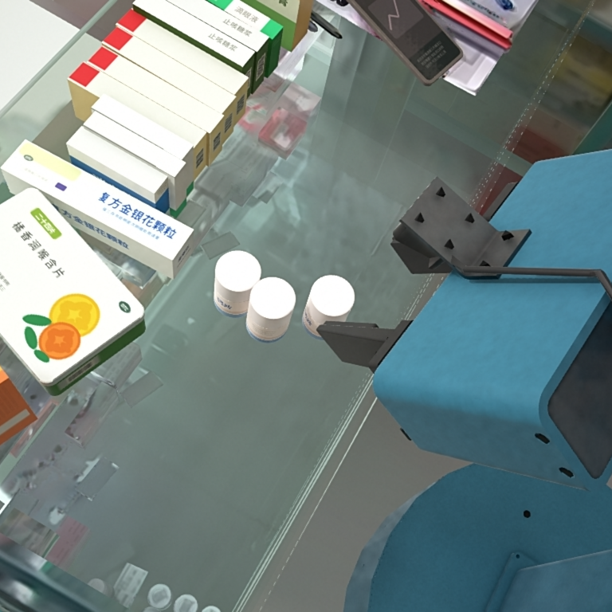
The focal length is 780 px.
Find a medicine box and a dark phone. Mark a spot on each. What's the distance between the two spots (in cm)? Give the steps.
Medicine box: at (132, 25), depth ≈ 79.0 cm
Dark phone: at (431, 62), depth ≈ 91.1 cm
Difference in the image plane ≈ 31.1 cm
Depth difference = 91.1 − 79.0 = 12.1 cm
Total distance = √(difference in the image plane² + depth difference²) = √(31.1² + 12.1²) = 33.4 cm
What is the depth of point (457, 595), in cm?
124.7
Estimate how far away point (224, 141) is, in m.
0.826
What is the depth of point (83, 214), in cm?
72.3
